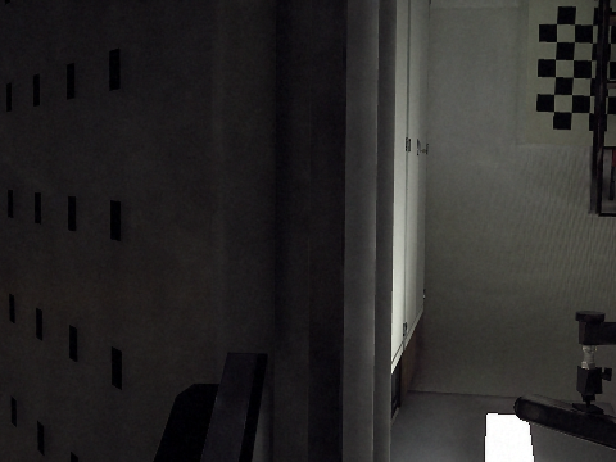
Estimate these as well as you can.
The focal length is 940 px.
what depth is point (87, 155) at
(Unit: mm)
Maybe 257 millimetres.
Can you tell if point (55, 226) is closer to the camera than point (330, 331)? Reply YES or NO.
NO
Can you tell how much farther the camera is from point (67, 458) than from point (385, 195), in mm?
About 121 millimetres further away.
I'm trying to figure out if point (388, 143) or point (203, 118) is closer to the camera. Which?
Point (388, 143) is closest.
